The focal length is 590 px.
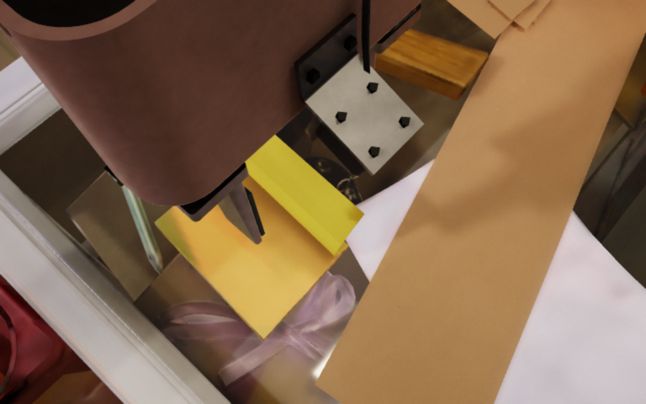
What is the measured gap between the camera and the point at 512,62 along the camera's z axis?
1.551 ft

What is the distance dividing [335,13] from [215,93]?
1.94 inches

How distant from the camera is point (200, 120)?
166 mm

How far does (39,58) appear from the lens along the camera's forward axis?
130 mm

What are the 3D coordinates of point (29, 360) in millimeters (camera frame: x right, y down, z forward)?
(-398, 214, 804)

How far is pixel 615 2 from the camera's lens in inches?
19.86

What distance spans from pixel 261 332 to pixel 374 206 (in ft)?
0.39

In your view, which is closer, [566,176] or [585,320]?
[585,320]

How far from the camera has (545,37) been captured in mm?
485

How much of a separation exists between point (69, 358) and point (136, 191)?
73.1 cm

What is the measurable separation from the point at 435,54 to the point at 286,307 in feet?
0.71

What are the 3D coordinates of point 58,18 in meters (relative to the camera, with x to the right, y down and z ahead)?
(-0.055, -0.038, 0.124)

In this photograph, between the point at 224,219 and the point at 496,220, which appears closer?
the point at 224,219

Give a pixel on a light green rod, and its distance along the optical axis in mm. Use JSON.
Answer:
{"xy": [155, 254], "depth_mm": 387}

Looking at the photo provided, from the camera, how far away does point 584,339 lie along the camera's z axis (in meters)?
0.40

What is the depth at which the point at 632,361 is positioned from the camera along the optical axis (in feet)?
1.28

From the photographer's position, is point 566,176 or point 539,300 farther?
point 566,176

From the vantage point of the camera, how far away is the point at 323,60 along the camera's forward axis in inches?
7.53
